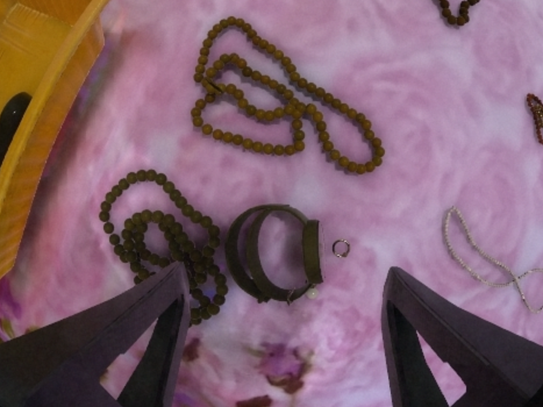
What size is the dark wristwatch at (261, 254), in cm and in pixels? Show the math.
Real size: about 6.1 cm
Edges: (225, 254), (325, 254)
Size in pixels = 325 - 225 = 100 px
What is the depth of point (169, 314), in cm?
8.7
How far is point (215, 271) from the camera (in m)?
0.181
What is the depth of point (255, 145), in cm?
19.0
